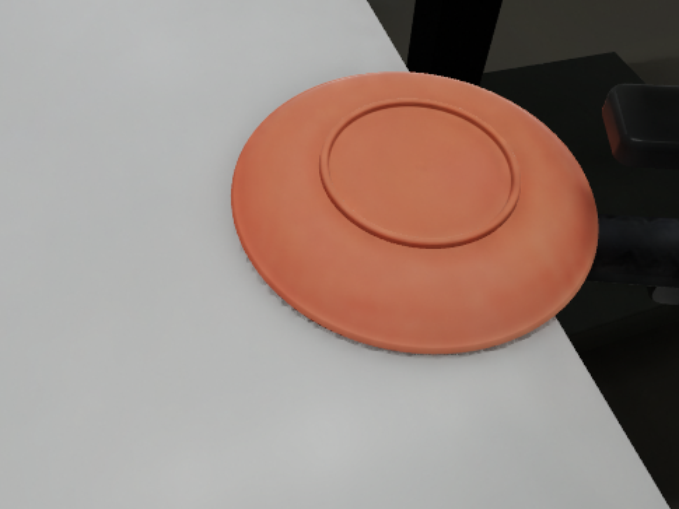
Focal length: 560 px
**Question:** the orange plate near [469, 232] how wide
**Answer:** 93 mm or so.

